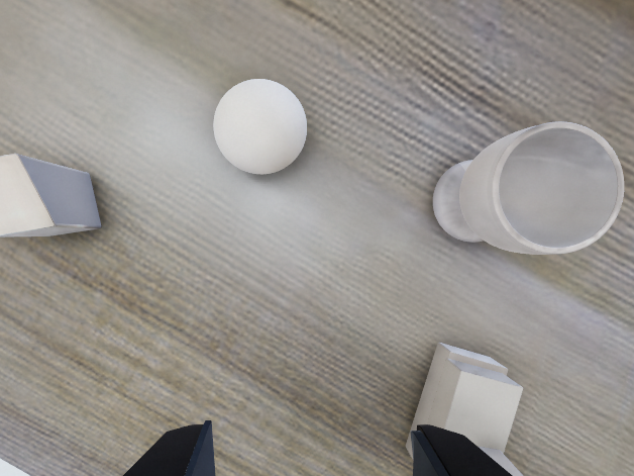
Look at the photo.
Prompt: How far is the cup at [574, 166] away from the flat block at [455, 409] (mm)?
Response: 114

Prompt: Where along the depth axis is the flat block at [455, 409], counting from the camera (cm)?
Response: 15

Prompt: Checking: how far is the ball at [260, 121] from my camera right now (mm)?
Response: 130

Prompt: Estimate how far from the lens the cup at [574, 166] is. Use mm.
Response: 137

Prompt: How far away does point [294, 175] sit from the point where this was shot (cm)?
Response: 17

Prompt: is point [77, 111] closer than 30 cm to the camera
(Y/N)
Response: Y

